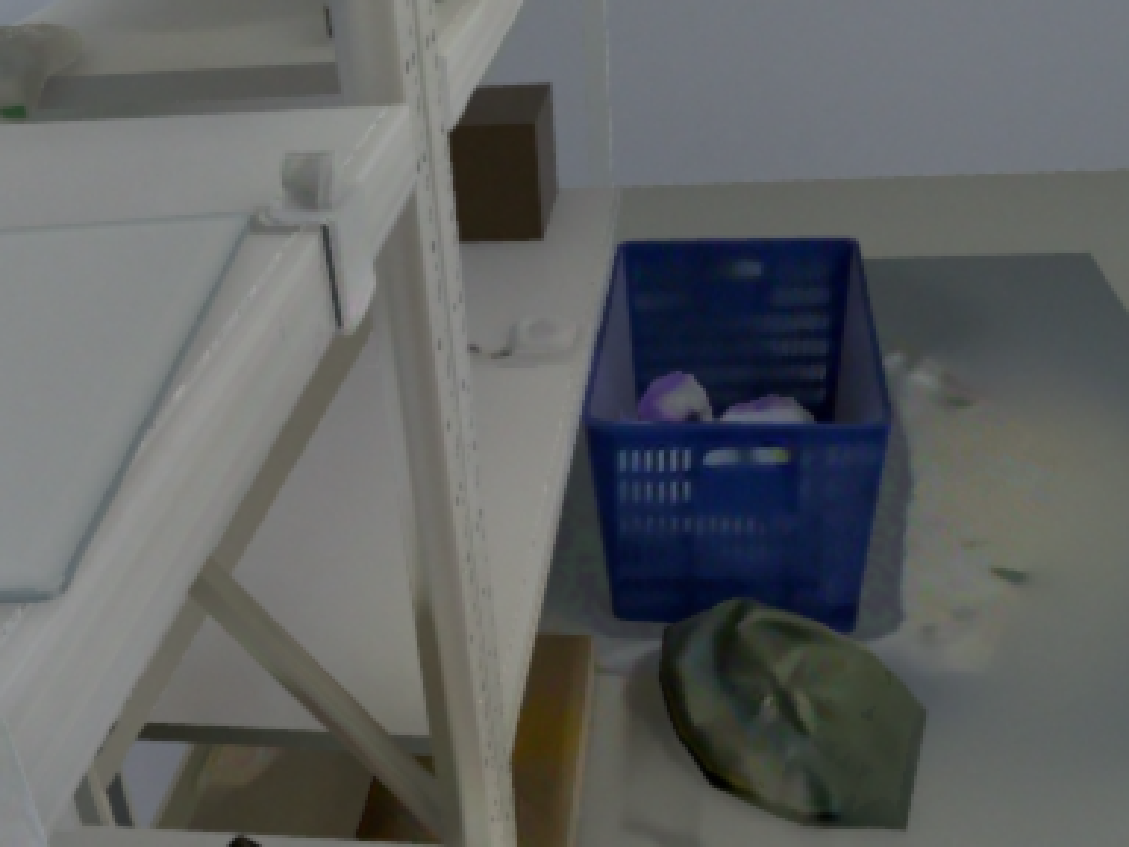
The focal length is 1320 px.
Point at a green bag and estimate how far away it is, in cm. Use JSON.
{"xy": [757, 707], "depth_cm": 147.8}
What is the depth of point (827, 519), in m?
1.604
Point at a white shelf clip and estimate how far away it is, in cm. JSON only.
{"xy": [345, 248], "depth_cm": 60.5}
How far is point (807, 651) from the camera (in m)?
1.570
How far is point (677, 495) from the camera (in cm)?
163.1
